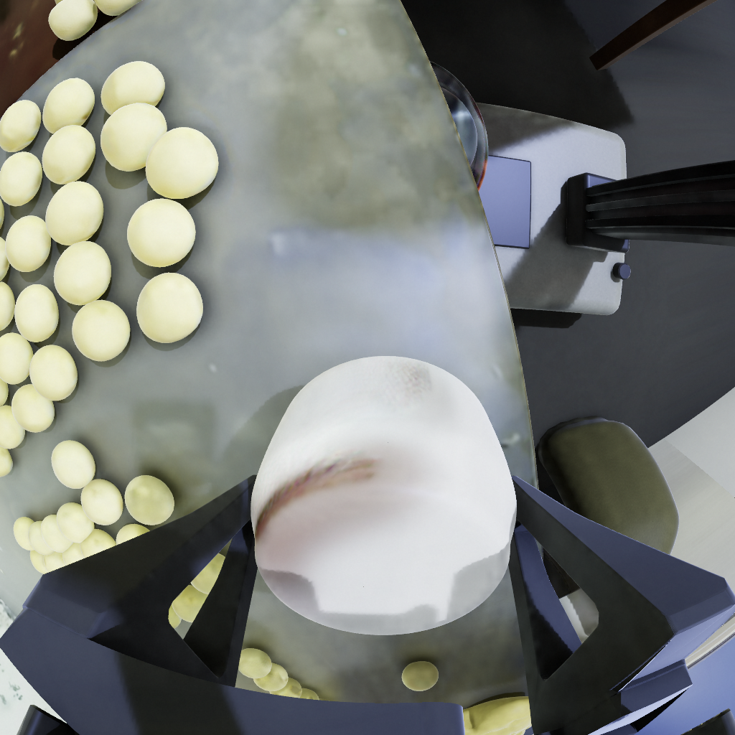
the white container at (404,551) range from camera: 0.075 meters
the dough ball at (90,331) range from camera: 0.147 meters
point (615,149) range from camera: 0.646 meters
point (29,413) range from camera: 0.166 meters
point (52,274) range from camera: 0.162 meters
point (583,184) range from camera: 0.615 meters
